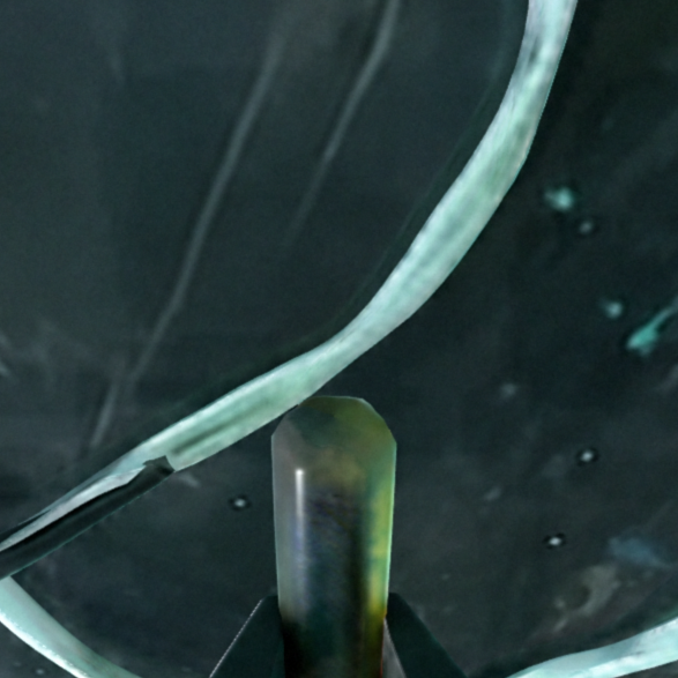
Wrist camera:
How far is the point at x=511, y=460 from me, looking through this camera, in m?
0.16 m from the camera.
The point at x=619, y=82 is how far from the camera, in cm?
The camera is 12 cm from the point at x=619, y=82.
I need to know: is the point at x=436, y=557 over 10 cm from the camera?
yes
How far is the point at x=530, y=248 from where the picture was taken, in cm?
I'd say 13 cm.
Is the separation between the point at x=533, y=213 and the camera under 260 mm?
yes
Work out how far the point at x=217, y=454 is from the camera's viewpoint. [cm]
Approximately 15 cm.
